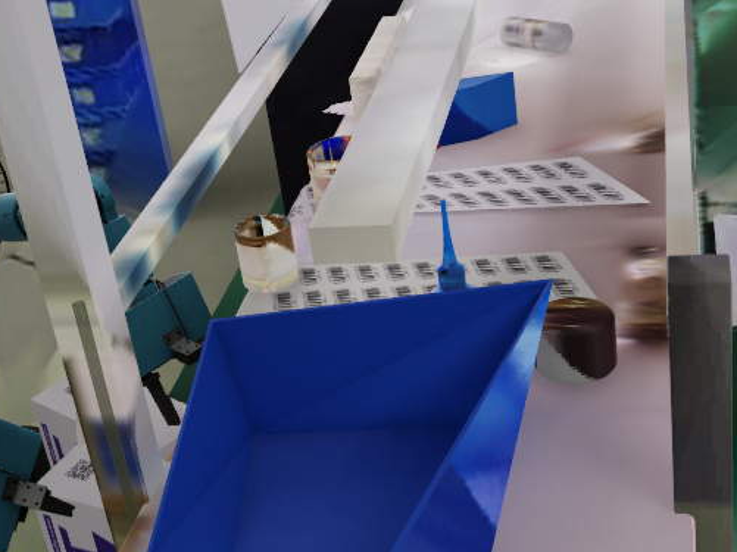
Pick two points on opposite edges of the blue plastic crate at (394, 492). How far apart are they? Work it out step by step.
Real size ≈ 24.7 cm
Opposite edges: (185, 413), (505, 485)
Apparent size = √((505 - 185)² + (485 - 413)²) = 328 px
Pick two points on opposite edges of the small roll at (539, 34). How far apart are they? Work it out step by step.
Real size ≈ 10.3 cm
Opposite edges: (500, 29), (571, 39)
Apparent size = √((571 - 500)² + (39 - 29)²) = 72 px
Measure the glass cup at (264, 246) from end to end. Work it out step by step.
Real size ≈ 8.2 cm
Opposite edges: (260, 214), (272, 291)
Apparent size = √((272 - 260)² + (291 - 214)²) = 78 px
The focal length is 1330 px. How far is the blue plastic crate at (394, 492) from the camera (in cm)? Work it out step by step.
Depth = focal length · real size / apparent size = 1330 · 24.7 / 328 = 100.2 cm
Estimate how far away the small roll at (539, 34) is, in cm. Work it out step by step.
Depth = focal length · real size / apparent size = 1330 · 10.3 / 72 = 190.3 cm
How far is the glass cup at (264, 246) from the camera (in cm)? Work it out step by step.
Depth = focal length · real size / apparent size = 1330 · 8.2 / 78 = 139.8 cm
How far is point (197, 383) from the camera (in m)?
1.020
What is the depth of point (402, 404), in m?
1.089
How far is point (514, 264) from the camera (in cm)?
131.0
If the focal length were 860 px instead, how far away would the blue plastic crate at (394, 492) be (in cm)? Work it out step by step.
Depth = focal length · real size / apparent size = 860 · 24.7 / 328 = 64.8 cm
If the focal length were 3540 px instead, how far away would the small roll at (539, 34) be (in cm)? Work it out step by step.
Depth = focal length · real size / apparent size = 3540 · 10.3 / 72 = 506.4 cm
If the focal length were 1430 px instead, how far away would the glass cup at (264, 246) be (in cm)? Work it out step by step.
Depth = focal length · real size / apparent size = 1430 · 8.2 / 78 = 150.3 cm
